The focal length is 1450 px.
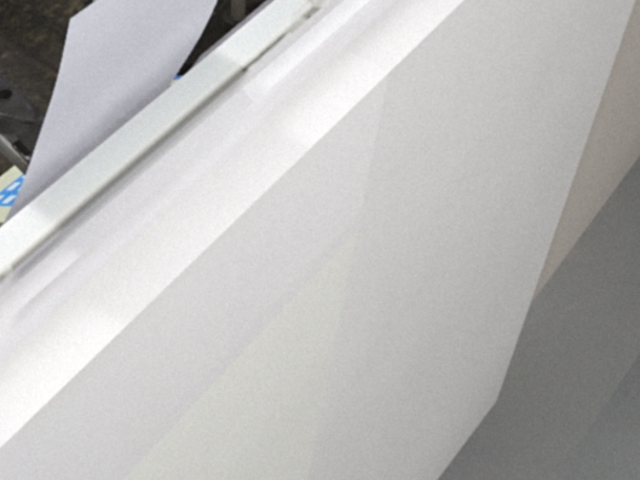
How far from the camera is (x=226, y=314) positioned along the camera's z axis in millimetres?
1129

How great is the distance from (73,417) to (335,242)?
37.7 centimetres

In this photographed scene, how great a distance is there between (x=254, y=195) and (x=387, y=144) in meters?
0.234

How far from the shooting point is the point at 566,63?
67.13 inches

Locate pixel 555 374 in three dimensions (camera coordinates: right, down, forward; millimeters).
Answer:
(414, 236, 2561)

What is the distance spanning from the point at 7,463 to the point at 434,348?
1005 millimetres

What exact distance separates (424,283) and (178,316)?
0.631 m

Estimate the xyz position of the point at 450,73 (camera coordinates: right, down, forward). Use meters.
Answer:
(0.118, -0.151, 1.326)

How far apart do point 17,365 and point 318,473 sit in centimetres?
76.1

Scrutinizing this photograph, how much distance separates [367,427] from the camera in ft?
5.730

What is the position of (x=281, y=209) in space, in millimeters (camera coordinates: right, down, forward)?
(-30, -23, 1119)

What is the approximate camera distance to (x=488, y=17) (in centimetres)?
134.2

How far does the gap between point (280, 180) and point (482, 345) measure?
1095 millimetres

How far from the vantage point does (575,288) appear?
2.704m

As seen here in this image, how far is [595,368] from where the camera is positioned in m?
2.581

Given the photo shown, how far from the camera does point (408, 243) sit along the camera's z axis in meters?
1.492

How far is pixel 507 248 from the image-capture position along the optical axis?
1.940m

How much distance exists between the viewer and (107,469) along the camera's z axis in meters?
1.070

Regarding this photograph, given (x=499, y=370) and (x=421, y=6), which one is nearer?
(x=421, y=6)
